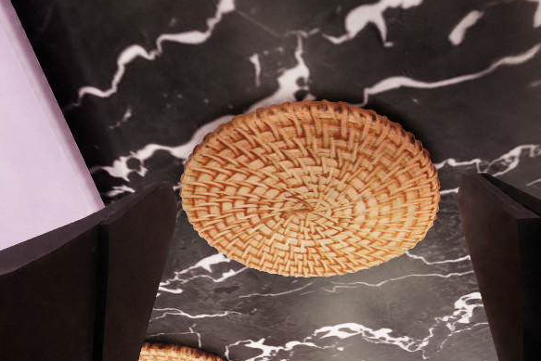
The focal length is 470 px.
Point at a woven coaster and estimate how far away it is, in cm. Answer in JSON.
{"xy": [379, 180], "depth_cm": 17.3}
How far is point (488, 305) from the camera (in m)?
0.131
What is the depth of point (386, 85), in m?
0.154
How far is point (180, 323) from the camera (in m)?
0.261
